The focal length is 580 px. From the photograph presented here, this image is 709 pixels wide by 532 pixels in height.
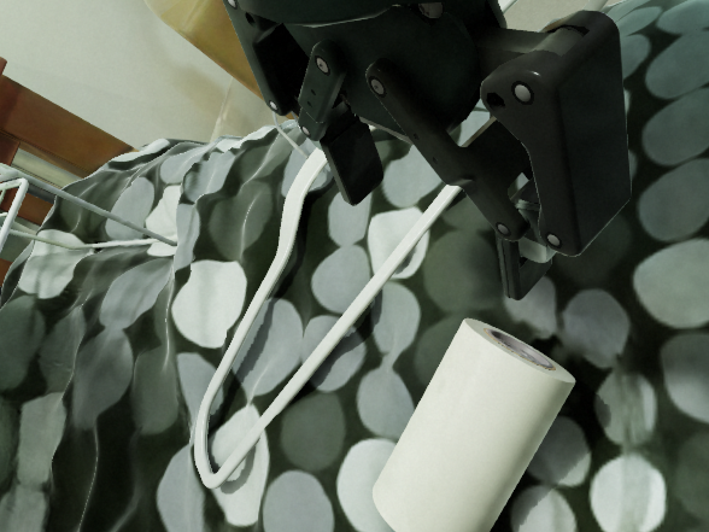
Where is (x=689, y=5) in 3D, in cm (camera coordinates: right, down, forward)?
(19.1, -14.9, 32.2)

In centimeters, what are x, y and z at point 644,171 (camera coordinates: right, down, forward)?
(14.8, -4.8, 29.0)

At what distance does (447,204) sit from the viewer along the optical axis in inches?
14.34

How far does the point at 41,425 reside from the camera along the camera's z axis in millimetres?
612

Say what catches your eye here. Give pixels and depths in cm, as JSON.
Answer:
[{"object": "white clothes hanger", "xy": [306, 181], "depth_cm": 45.6}]

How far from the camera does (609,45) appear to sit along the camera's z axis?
0.130 m

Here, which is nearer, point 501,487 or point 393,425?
point 501,487

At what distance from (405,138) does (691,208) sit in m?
0.156

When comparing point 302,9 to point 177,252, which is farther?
point 177,252

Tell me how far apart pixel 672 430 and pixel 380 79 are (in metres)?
0.203

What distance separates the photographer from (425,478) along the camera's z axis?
0.268 m

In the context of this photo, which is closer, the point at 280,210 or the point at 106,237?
the point at 280,210

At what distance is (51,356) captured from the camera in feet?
2.155

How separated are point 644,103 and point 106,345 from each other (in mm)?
509

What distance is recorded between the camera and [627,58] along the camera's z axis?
0.329m

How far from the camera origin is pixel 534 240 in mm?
178

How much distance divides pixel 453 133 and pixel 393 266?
0.367 feet

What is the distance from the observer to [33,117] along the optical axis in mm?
868
